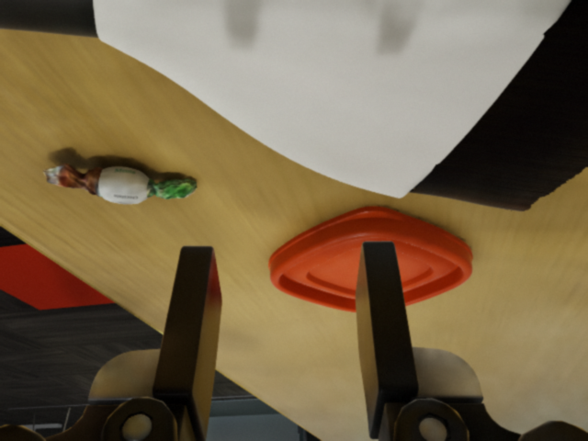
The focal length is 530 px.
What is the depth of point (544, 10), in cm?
13.9
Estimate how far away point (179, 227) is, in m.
0.306
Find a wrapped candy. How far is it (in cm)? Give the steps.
Position in the image: (134, 189)
Edge pixels: (44, 174), (190, 195)
Span in the image = √((190 - 44)² + (195 - 174)²) = 148 px
Actual span ≈ 6.6 cm
Distance = focal length · actual span / span in the image = 530 · 6.6 / 148 = 23.6 cm
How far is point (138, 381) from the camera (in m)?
0.097
